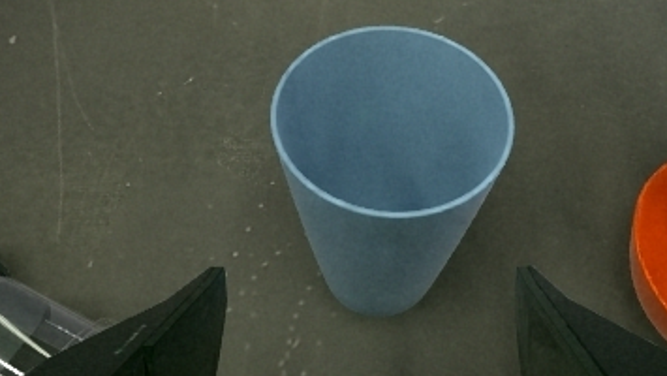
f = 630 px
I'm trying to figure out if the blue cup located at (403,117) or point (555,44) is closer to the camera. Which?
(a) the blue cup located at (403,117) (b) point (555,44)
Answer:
(a) the blue cup located at (403,117)
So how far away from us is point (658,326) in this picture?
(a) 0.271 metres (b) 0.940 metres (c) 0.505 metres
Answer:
(a) 0.271 metres
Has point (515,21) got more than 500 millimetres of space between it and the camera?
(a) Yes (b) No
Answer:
(b) No
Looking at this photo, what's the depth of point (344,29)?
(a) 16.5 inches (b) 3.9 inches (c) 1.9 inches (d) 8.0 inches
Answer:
(a) 16.5 inches
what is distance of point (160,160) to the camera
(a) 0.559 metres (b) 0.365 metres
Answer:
(b) 0.365 metres
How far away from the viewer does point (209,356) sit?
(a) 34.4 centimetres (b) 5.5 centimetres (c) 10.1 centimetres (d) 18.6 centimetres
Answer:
(d) 18.6 centimetres
